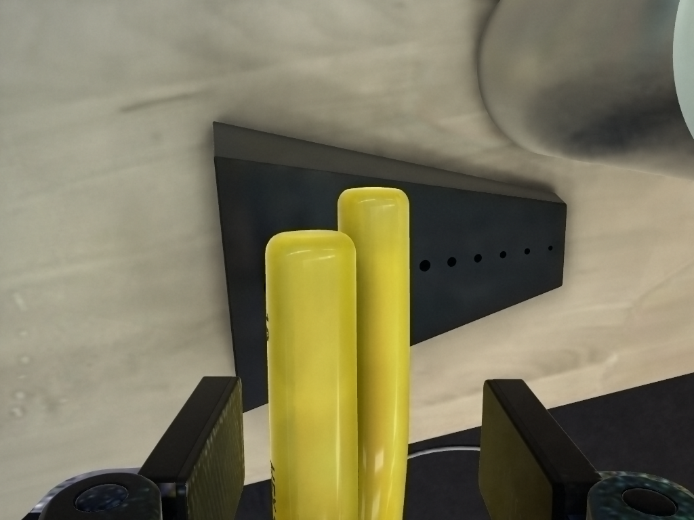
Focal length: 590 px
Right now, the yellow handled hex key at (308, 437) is 1.6 cm from the gripper tips.
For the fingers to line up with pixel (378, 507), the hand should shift 0.5 cm right.
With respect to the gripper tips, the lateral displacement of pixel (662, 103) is 9.5 cm right.
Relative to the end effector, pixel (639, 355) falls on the right.
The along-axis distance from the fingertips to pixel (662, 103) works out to 8.4 cm.
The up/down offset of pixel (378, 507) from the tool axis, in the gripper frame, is 4.0 cm down.
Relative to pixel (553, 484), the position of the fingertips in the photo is higher.
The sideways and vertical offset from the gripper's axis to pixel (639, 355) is 18.6 cm right and 7.5 cm down.
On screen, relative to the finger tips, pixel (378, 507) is lower.
